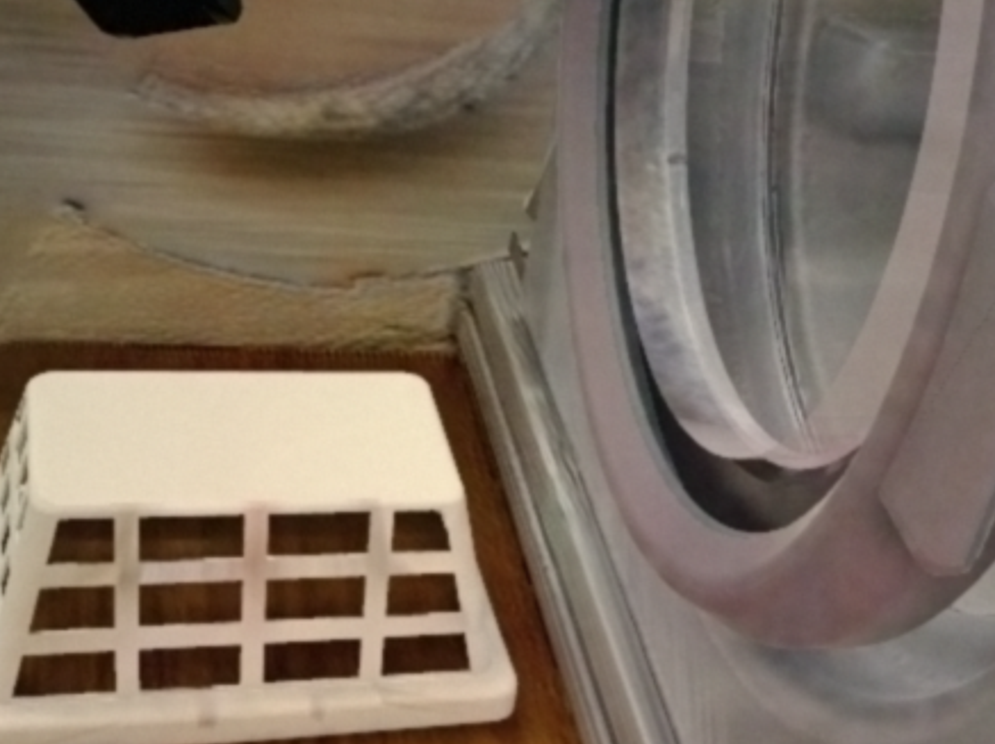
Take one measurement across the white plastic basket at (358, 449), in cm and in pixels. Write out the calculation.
Actual span ≈ 10.1 cm
Opposite edges: (215, 370), (237, 741)
Apparent span = sqrt((237 - 215)^2 + (741 - 370)^2) = 372 px
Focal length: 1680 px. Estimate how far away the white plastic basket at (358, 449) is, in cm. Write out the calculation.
Depth = focal length * actual span / apparent span = 1680 * 10.1 / 372 = 45.6 cm
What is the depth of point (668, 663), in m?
0.425
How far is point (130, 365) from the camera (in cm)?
57.2
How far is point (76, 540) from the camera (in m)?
0.497
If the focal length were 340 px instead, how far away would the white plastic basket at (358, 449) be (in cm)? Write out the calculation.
Depth = focal length * actual span / apparent span = 340 * 10.1 / 372 = 9.2 cm
